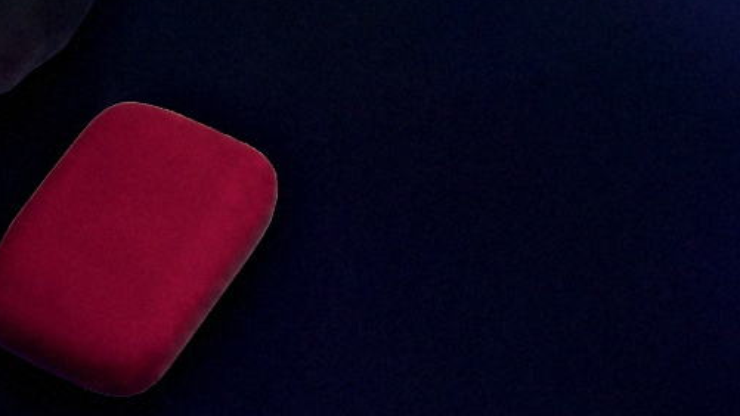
**distance camera the point at x=556, y=214
a. 0.670 m b. 0.379 m c. 0.214 m**
b

**Quick one: depth of the point at x=694, y=183?
a. 0.247 m b. 0.377 m**
b

**Find the distance between the point at x=84, y=320 and the camera.
a. 0.351 m b. 0.513 m**
a

**Tell me the distance from the viewpoint to the point at x=248, y=270.
a. 0.379 m b. 0.204 m**
a

**From the camera, how far is the point at x=111, y=124?
a. 0.591 m b. 0.374 m c. 0.237 m**
b

**Is the point at x=594, y=244 less than 0.2 m from the camera?
a. Yes b. No**
b

